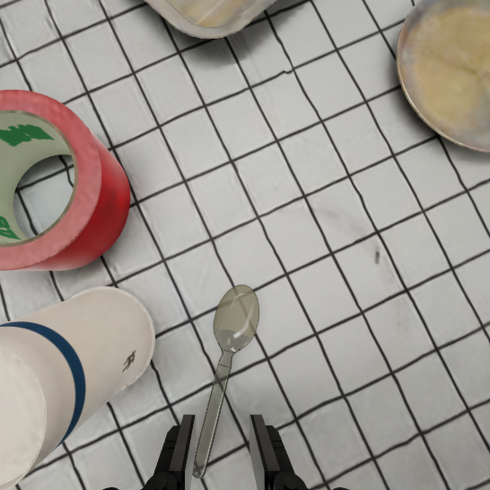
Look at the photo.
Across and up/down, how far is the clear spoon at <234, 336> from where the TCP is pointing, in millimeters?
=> The offset is 9 mm right and 45 mm up.
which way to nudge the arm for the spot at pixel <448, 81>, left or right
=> right
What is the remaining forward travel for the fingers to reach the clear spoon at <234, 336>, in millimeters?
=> 30 mm in the pointing direction.
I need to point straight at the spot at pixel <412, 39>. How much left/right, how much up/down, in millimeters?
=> Move 146 mm right and 268 mm up to align with the spot at pixel <412, 39>.
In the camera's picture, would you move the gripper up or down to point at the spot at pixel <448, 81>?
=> Shift up, then it points at the spot at pixel <448, 81>.
